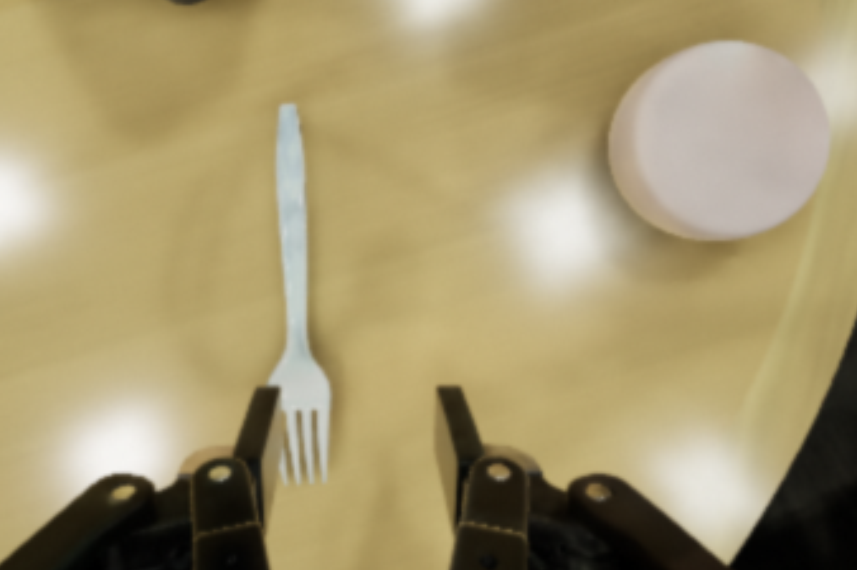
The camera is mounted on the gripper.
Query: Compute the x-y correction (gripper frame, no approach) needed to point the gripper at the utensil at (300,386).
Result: left by 0.023 metres; down by 0.024 metres
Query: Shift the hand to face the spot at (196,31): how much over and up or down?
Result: left by 0.069 metres; up by 0.115 metres
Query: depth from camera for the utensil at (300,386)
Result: approx. 0.234 metres
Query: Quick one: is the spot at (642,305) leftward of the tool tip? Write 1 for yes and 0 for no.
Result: 0
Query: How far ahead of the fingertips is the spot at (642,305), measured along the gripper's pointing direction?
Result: approx. 0.084 metres
